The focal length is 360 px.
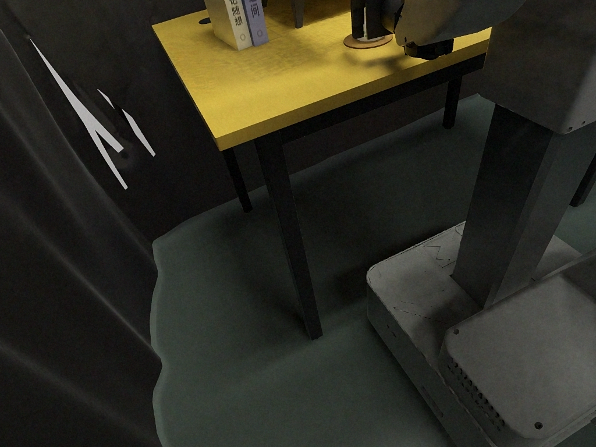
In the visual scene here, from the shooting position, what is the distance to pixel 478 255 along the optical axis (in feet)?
2.54

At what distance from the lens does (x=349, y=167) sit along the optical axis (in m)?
1.68

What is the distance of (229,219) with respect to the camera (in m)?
1.56

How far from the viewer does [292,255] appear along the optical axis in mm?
812

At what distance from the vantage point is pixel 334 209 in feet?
4.92

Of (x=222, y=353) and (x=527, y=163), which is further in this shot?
(x=222, y=353)

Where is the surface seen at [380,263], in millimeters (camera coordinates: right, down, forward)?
(224, 108, 971)

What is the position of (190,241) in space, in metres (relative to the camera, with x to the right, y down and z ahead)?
(-0.450, 0.074, 1.499)

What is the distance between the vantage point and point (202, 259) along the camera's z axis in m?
1.42

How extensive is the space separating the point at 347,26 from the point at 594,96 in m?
0.54

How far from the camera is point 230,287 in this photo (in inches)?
51.11

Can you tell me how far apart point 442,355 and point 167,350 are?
84.8 centimetres

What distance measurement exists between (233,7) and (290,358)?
3.034ft

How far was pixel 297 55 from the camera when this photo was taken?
2.440 ft

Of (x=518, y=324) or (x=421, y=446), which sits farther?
(x=421, y=446)

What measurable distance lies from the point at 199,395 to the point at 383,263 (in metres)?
0.65

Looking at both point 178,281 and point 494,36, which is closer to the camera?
point 494,36
